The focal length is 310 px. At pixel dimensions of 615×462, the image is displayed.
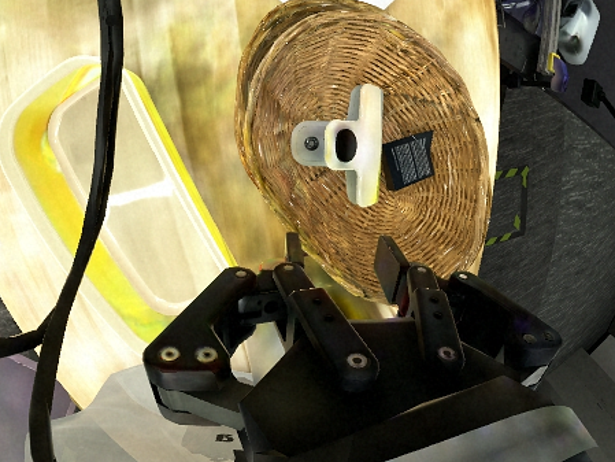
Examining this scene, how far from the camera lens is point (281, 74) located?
6.79 inches

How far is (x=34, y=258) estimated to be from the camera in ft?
0.768

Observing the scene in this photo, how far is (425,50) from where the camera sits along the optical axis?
0.580 feet

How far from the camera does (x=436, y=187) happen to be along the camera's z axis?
260mm

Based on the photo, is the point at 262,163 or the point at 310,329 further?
the point at 262,163

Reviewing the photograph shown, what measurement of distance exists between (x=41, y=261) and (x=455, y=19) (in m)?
0.468

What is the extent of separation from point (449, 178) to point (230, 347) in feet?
0.737

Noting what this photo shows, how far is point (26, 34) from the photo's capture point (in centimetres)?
14.8

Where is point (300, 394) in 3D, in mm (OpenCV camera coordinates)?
(-1, 40, 70)

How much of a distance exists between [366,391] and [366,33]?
195 millimetres

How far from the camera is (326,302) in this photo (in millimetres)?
96

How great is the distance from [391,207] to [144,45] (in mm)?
239

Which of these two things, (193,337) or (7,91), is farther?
(7,91)

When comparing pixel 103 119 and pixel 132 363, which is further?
pixel 132 363

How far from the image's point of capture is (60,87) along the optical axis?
15.1 centimetres

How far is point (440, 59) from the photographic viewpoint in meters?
0.178

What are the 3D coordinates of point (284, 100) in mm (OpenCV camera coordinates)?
(-15, -88, 200)

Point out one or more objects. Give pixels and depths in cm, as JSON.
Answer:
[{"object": "small black packet", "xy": [411, 166], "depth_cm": 24.2}, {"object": "white bag clip", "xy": [359, 148], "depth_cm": 19.8}, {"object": "wicker basket", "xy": [286, 56], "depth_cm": 16.3}]
